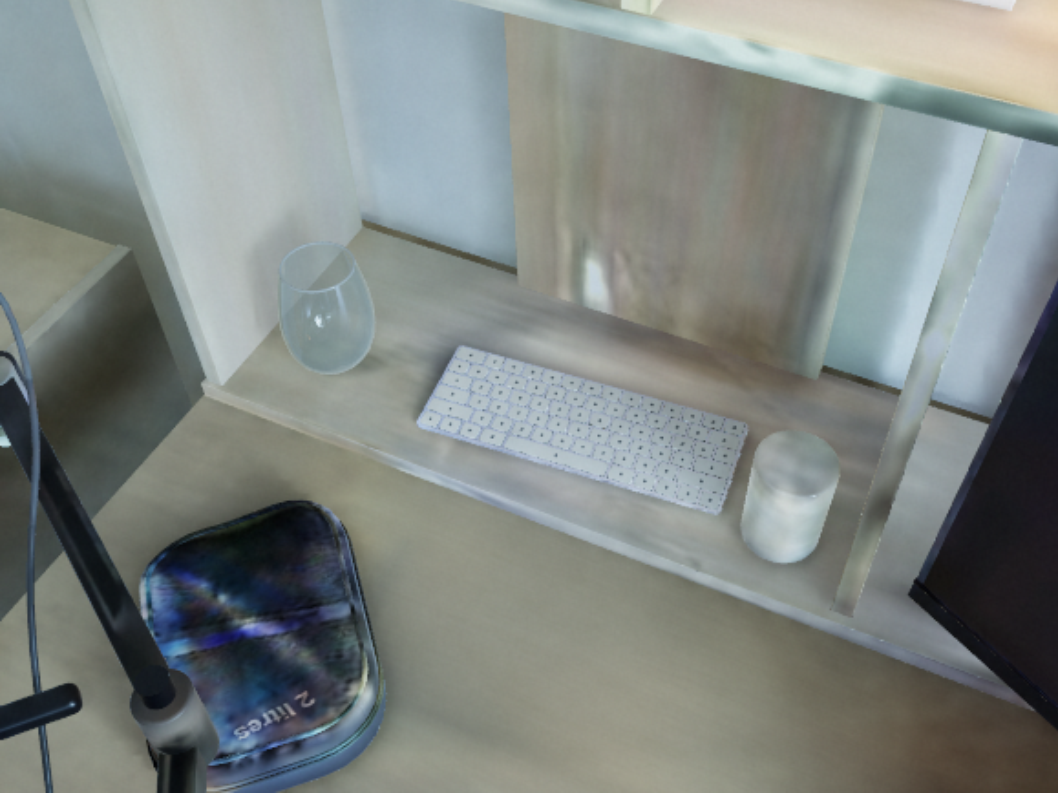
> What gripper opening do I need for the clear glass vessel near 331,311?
Around 8.3 centimeters.
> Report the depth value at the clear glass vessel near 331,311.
Around 95.4 centimeters.
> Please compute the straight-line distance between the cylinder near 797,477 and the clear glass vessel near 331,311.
Around 41.5 centimeters.
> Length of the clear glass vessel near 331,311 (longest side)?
Around 11.9 centimeters.
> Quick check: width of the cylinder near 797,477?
Around 6.2 centimeters.
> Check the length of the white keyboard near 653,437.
Around 27.6 centimeters.
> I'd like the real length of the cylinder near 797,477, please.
Around 10.9 centimeters.
